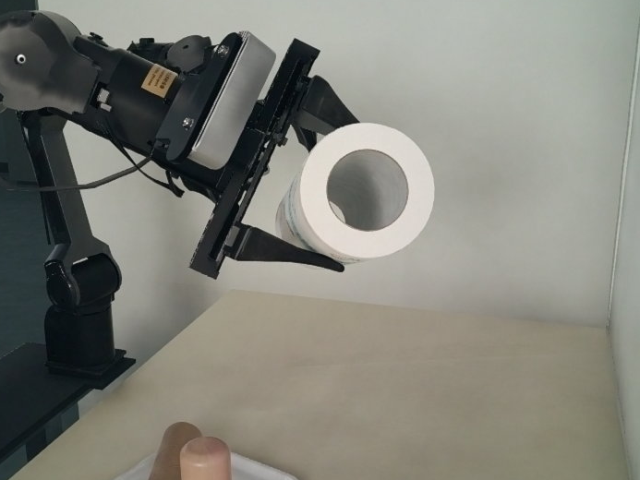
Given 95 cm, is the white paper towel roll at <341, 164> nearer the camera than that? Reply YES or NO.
YES

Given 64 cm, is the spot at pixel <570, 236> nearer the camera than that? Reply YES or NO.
NO

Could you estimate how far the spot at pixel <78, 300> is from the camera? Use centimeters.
I'd say 104.7 cm.

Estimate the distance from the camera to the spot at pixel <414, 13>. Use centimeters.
The depth is 131.1 cm.

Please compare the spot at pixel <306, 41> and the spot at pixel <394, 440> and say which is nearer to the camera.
The nearer one is the spot at pixel <394, 440>.

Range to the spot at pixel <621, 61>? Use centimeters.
The spot at pixel <621, 61> sits about 124.4 cm away.

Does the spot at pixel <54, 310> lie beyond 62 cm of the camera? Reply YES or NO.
YES

